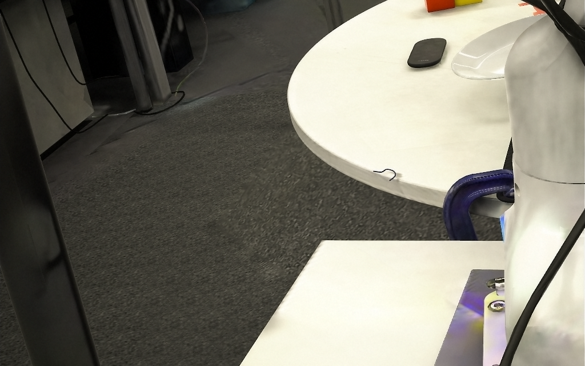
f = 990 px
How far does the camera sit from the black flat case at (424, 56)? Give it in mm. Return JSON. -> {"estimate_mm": 1542}
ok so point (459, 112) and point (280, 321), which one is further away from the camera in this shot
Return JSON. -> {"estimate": "point (459, 112)"}
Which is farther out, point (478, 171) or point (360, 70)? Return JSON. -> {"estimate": "point (360, 70)"}
